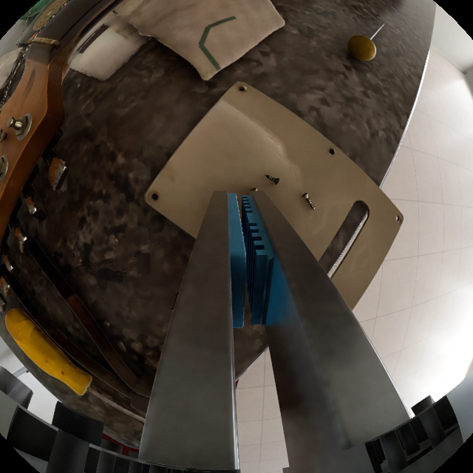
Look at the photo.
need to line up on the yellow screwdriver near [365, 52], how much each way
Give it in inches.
3.8 to the right, 4.4 up

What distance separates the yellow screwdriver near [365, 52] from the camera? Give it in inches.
3.7

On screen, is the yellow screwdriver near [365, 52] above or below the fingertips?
above

